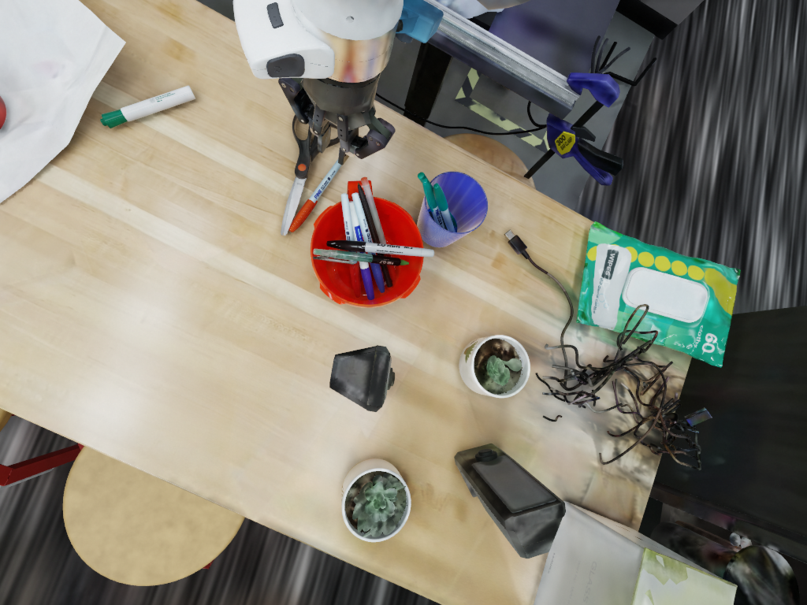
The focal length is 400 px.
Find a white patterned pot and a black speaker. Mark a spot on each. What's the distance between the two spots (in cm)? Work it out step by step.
White patterned pot: pixel (504, 362), depth ≈ 52.5 cm
Black speaker: pixel (504, 499), depth ≈ 39.9 cm
Difference across the image ≈ 12.3 cm
Depth difference = 52.5 - 39.9 = 12.6 cm
Total distance = √(difference across the image² + depth difference²) = √(12.3² + 12.6²) = 17.6 cm
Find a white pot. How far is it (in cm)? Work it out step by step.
Location: (366, 511)
Edges: (341, 500), (410, 500)
Size in the image = 410 - 341 = 69 px
True size ≈ 8.1 cm
Distance = focal length · true size / size in the image = 400 · 8.1 / 69 = 47.0 cm
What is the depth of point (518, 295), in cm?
59.0
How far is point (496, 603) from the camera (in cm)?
51.8
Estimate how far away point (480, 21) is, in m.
0.694
